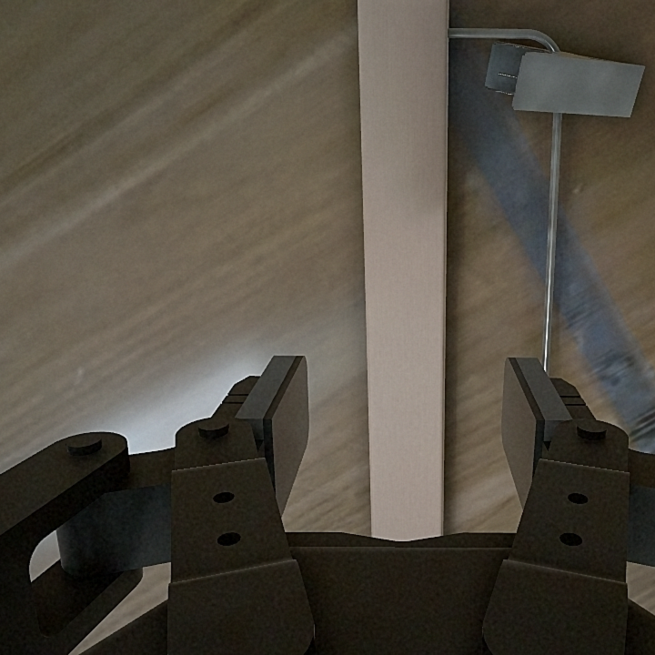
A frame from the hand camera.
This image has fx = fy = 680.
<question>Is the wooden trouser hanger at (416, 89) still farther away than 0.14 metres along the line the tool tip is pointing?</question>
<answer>Nope</answer>
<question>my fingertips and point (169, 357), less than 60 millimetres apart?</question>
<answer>Nope</answer>
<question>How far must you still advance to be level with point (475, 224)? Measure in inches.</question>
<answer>Still 3.9 inches.</answer>
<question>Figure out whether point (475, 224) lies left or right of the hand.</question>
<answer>Easy: right.</answer>
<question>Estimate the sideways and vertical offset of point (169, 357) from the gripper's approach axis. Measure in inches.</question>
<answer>The sideways and vertical offset from the gripper's axis to point (169, 357) is 3.5 inches left and 0.9 inches down.</answer>
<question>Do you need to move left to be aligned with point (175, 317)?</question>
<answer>Yep</answer>
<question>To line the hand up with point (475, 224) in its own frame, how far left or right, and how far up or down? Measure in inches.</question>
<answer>The gripper should go 1.0 inches right and 1.0 inches up.</answer>
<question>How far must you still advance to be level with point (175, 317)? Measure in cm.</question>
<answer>Roughly 9.8 centimetres.</answer>
